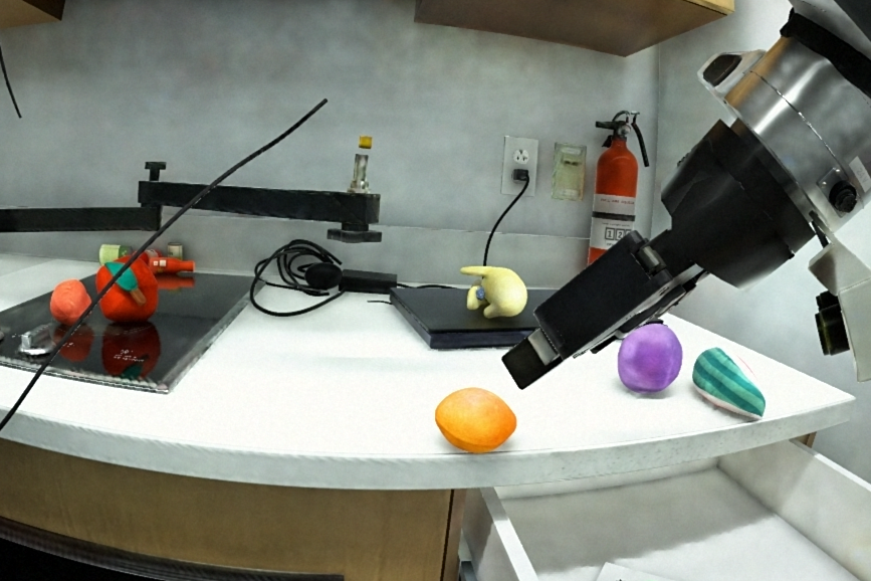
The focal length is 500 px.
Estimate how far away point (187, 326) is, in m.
0.526
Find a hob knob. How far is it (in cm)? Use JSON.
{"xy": [38, 340], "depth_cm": 37.4}
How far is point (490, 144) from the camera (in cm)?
94.3
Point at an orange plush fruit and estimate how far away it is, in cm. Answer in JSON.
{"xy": [473, 415], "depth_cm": 31.6}
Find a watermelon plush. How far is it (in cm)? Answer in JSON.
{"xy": [728, 369], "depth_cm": 39.8}
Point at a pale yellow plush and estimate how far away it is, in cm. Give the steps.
Pixel: (497, 287)
Endpoints: (468, 293), (525, 288)
Size in the image = √((525 - 468)² + (293 - 288)²) = 57 px
Actual size ≈ 7.4 cm
Depth = focal length · actual size / size in the image = 500 · 7.4 / 57 = 64.9 cm
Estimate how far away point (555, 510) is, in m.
0.491
